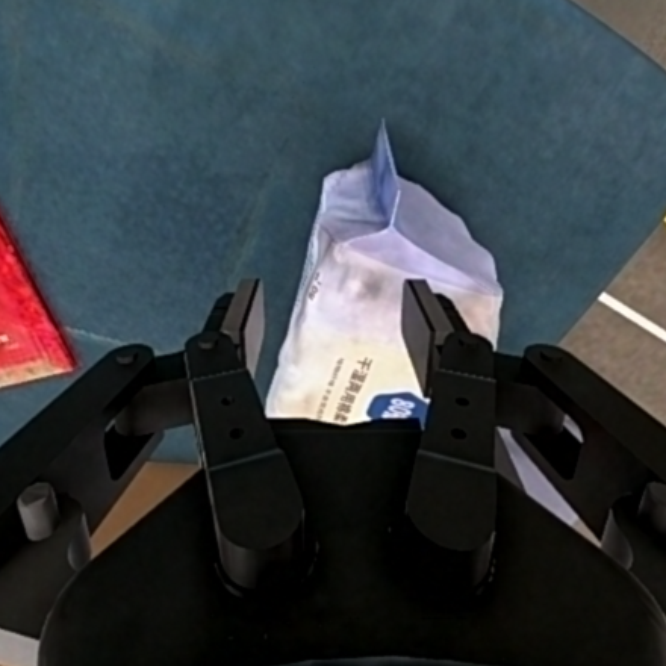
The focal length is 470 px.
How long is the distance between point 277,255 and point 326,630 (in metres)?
0.305

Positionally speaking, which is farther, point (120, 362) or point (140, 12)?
point (140, 12)

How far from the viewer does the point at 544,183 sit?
0.322 metres

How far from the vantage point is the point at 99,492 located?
10.3 cm

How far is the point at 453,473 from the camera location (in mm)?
77

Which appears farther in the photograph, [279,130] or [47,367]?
[47,367]

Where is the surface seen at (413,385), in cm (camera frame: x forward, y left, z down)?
(28.5, -4.7, 2.6)

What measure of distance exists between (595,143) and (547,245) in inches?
3.09

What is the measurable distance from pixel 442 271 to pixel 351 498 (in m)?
0.181

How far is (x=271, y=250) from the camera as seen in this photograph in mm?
350

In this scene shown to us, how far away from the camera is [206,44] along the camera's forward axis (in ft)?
0.895

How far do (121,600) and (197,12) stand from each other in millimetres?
314

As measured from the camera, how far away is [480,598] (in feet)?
0.232

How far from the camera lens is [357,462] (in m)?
0.090

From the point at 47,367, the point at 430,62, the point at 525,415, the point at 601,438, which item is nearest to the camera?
the point at 601,438

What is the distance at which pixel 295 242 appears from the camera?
34.7cm

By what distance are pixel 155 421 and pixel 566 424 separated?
95.1cm

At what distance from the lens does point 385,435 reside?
9.6 centimetres

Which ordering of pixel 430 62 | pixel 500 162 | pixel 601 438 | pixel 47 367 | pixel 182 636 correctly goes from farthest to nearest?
1. pixel 47 367
2. pixel 500 162
3. pixel 430 62
4. pixel 601 438
5. pixel 182 636

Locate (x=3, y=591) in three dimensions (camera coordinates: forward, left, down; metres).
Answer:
(0.076, 0.049, 0.037)

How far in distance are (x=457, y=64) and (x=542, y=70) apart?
0.182 feet

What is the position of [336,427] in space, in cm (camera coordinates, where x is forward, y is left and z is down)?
(9.8, -0.1, 1.7)
